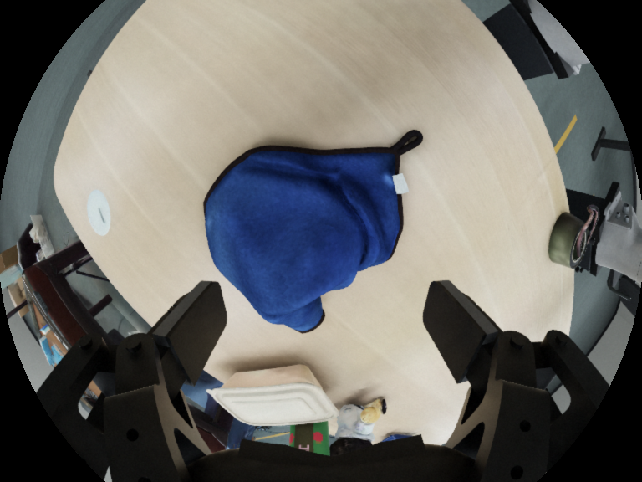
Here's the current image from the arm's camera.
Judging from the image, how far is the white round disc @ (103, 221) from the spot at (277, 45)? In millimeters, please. 339
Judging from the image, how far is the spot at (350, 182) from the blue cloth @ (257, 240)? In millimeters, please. 98
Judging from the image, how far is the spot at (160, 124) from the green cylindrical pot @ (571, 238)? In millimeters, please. 599
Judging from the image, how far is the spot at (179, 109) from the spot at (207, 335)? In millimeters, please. 247
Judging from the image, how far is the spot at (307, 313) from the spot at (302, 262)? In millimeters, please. 70
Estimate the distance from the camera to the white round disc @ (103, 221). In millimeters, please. 223
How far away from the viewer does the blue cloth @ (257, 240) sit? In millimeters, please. 173
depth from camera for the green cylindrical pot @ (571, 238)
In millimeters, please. 190
